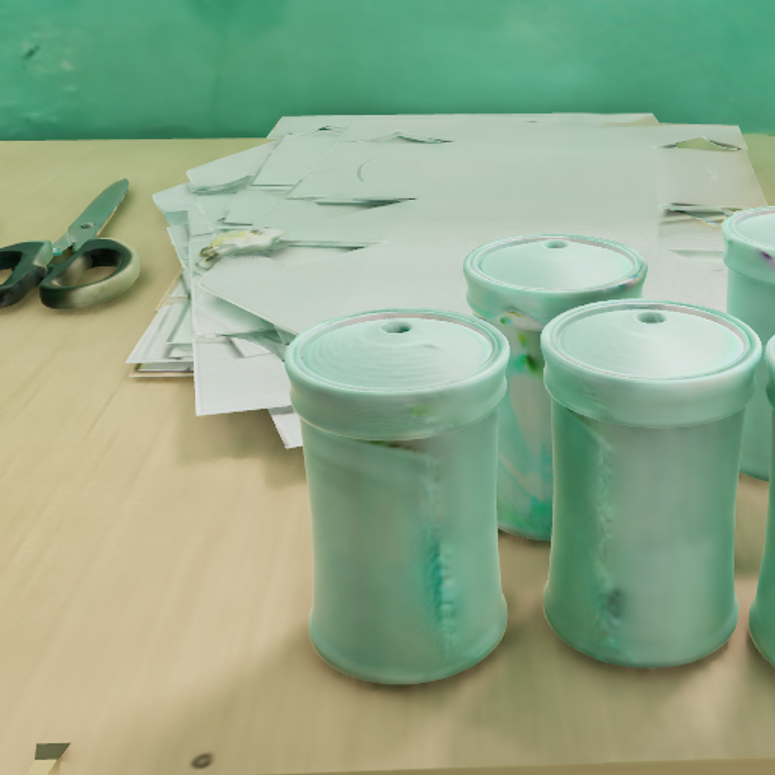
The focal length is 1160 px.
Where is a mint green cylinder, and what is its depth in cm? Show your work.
Location: (403, 600)
Endpoints: (311, 552), (497, 543)
Span in pixels = √((497 - 311)² + (552 - 543)²) = 186 px
Physical span ≈ 4.5 cm
Distance = focal length × physical span / span in pixels = 1160 × 4.5 / 186 = 28.1 cm
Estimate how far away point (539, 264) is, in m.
0.32
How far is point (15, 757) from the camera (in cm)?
25.3
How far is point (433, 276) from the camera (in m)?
0.48
